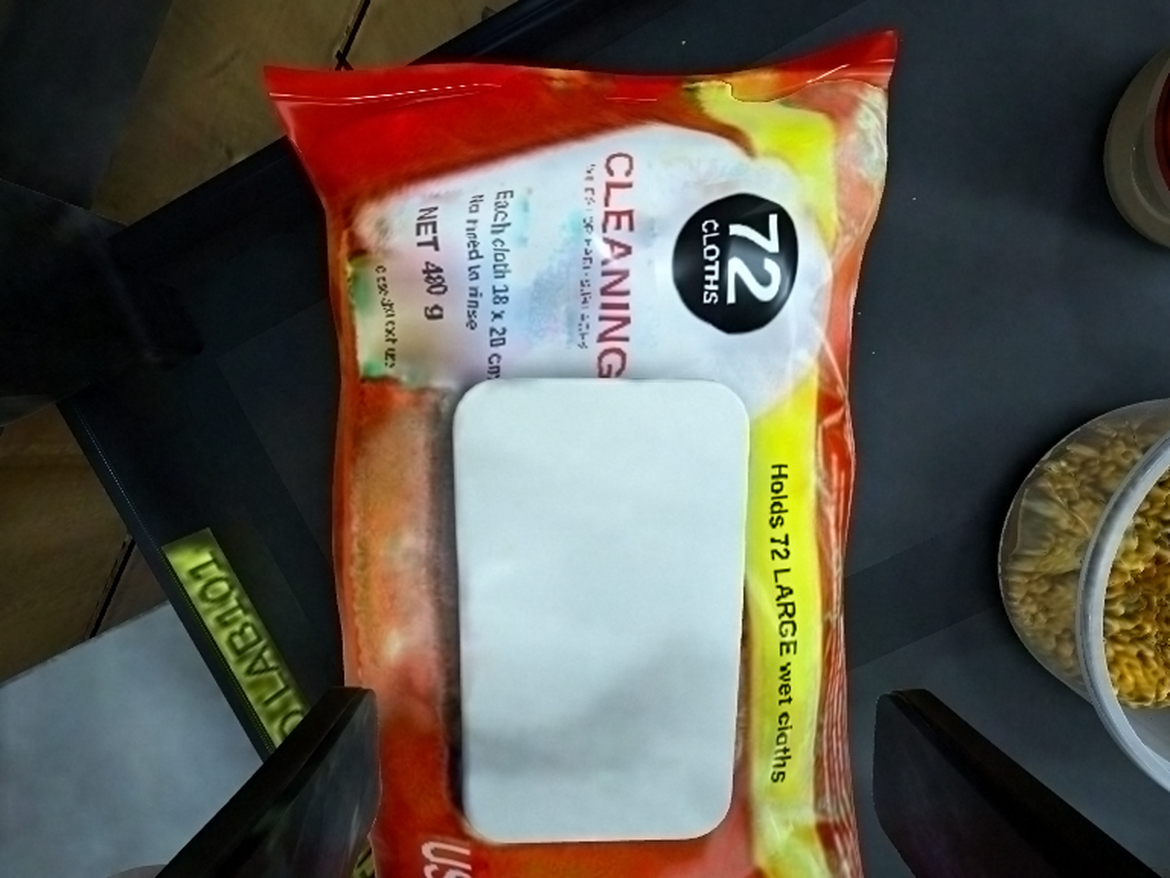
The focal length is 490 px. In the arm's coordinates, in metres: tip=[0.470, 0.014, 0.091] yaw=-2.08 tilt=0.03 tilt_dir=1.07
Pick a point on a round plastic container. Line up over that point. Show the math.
Round plastic container: at (1094, 509)
Going straight down, the gripper lands at: (617, 642)
Offset right in the picture ≈ 0.124 m
Offset up in the picture ≈ 0.027 m
Picture right, in the arm's axes = (cos(yaw), sin(yaw)) = (cos(-2.08), sin(-2.08)) = (-0.487, -0.873)
Picture up, in the arm's axes = (-sin(yaw), cos(yaw)) = (0.873, -0.487)
Move = offset right × picture right + offset up × picture up = 0.124 × (-0.487, -0.873) + 0.027 × (0.873, -0.487) = (-0.037, -0.121) m
New position = tip + move = (0.470, 0.014) + (-0.037, -0.121) = (0.433, -0.107) m
Length of the move = √((-0.037)² + (-0.121)²) = 0.127 m
Already lined up (within 0.02 m)? 0.127 ≥ 0.02, so no
